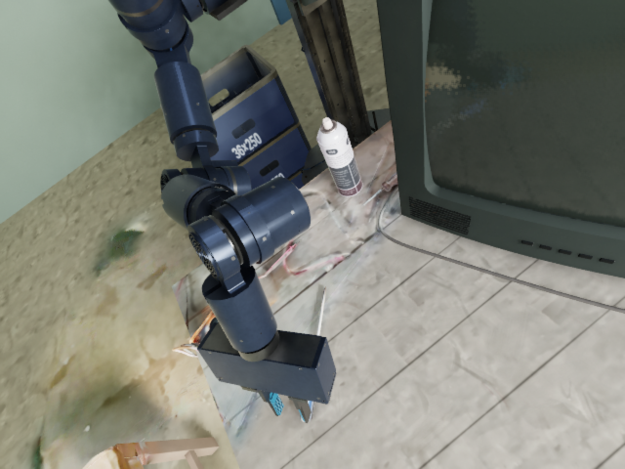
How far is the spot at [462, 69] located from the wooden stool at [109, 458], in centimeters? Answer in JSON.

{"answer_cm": 122.3}

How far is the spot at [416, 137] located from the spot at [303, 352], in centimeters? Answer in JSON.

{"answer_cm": 31.1}

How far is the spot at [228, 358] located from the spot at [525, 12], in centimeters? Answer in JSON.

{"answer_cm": 45.1}

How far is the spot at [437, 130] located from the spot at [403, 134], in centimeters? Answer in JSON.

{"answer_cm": 4.9}

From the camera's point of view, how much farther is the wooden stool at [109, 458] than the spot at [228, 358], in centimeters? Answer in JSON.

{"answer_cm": 51.4}

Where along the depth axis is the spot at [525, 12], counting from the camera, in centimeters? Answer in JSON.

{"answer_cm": 26.2}

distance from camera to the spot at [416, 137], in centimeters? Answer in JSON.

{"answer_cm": 43.2}

